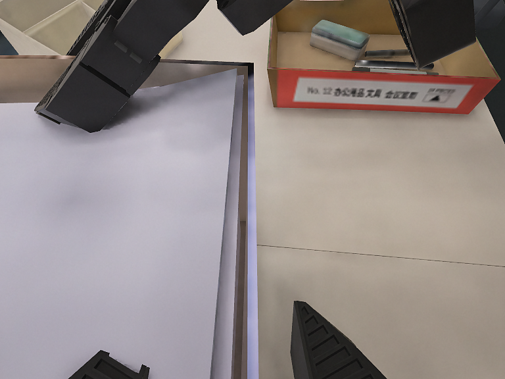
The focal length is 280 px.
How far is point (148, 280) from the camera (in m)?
0.097
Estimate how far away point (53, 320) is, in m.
0.095
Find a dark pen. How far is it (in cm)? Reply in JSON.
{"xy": [382, 54], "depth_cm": 52.8}
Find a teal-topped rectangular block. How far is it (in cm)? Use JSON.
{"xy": [350, 44], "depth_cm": 50.5}
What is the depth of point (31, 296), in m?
0.102
